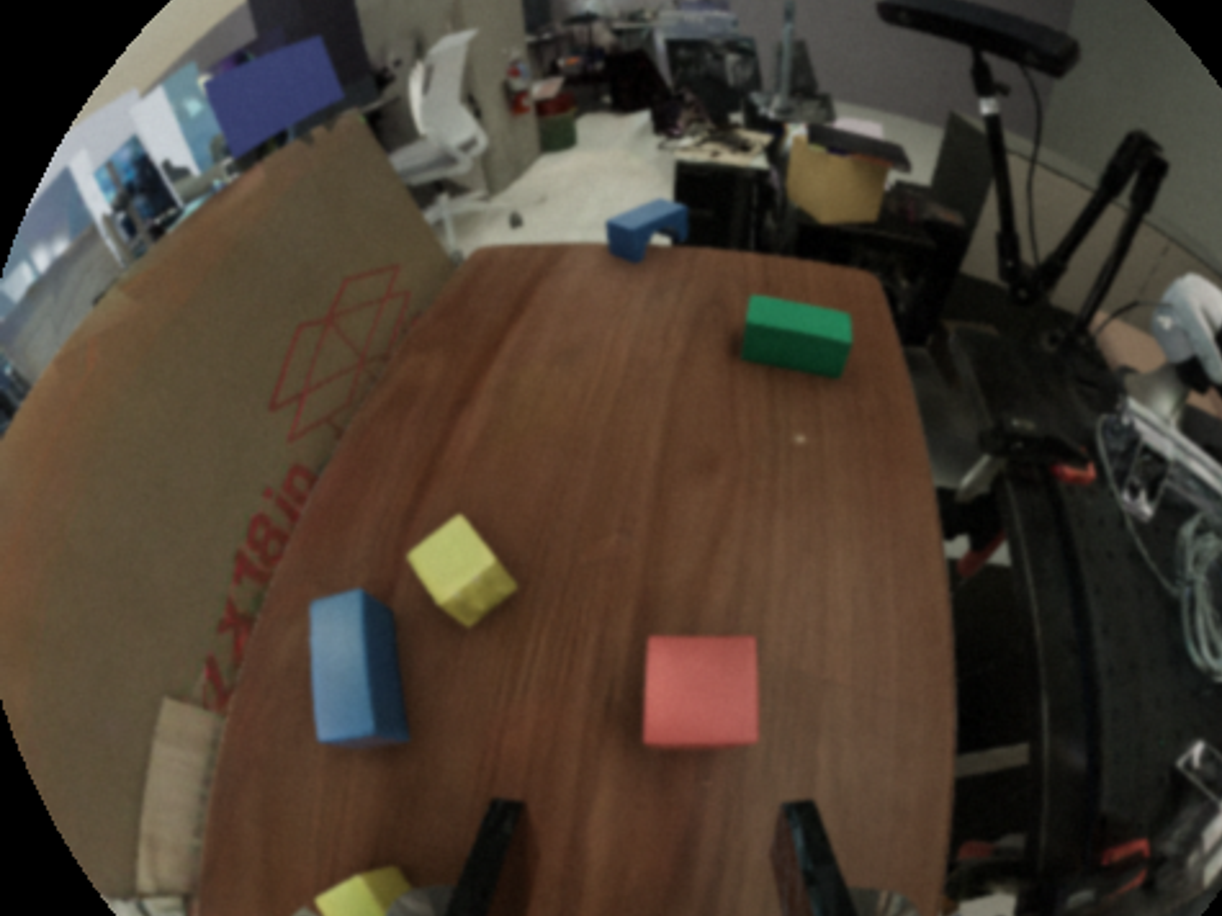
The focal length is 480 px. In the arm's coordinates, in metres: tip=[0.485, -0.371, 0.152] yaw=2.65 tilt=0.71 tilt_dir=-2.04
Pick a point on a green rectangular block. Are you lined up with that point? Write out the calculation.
Green rectangular block: at (785, 340)
Going straight down, the gripper lands at: (660, 798)
Offset right in the image ≈ 0.070 m
Offset up in the image ≈ 0.214 m
Image right, in the arm's axes = (cos(yaw), sin(yaw)) = (cos(2.65), sin(2.65)) = (-0.882, 0.472)
Image up, in the arm's axes = (-sin(yaw), cos(yaw)) = (-0.472, -0.882)
Move = offset right × image right + offset up × image up = 0.070 × (-0.882, 0.472) + 0.214 × (-0.472, -0.882) = (-0.163, -0.156) m
New position = tip + move = (0.485, -0.371) + (-0.163, -0.156) = (0.322, -0.527) m
Length of the move = √((-0.163)² + (-0.156)²) = 0.226 m
Lined up (within 0.02 m)? 0.226 ≥ 0.02, so no
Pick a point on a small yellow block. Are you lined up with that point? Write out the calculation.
Small yellow block: at (484, 585)
Going straight down, the gripper lands at: (660, 798)
Offset right in the image ≈ -0.067 m
Offset up in the image ≈ 0.078 m
Image right, in the arm's axes = (cos(yaw), sin(yaw)) = (cos(2.65), sin(2.65)) = (-0.882, 0.472)
Image up, in the arm's axes = (-sin(yaw), cos(yaw)) = (-0.472, -0.882)
Move = offset right × image right + offset up × image up = -0.067 × (-0.882, 0.472) + 0.078 × (-0.472, -0.882) = (0.022, -0.100) m
New position = tip + move = (0.485, -0.371) + (0.022, -0.100) = (0.507, -0.471) m
Length of the move = √(0.022² + (-0.100)²) = 0.102 m
Lined up (within 0.02 m)? 0.102 ≥ 0.02, so no
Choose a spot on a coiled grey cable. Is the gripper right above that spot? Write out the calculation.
Coiled grey cable: at (1187, 557)
Going straight down, the gripper lands at: (660, 798)
Offset right in the image ≈ 0.378 m
Offset up in the image ≈ 0.072 m
Image right, in the arm's axes = (cos(yaw), sin(yaw)) = (cos(2.65), sin(2.65)) = (-0.882, 0.472)
Image up, in the arm's axes = (-sin(yaw), cos(yaw)) = (-0.472, -0.882)
Move = offset right × image right + offset up × image up = 0.378 × (-0.882, 0.472) + 0.072 × (-0.472, -0.882) = (-0.367, 0.115) m
New position = tip + move = (0.485, -0.371) + (-0.367, 0.115) = (0.118, -0.256) m
Length of the move = √((-0.367)² + 0.115²) = 0.385 m
Lined up (within 0.02 m)? 0.385 ≥ 0.02, so no
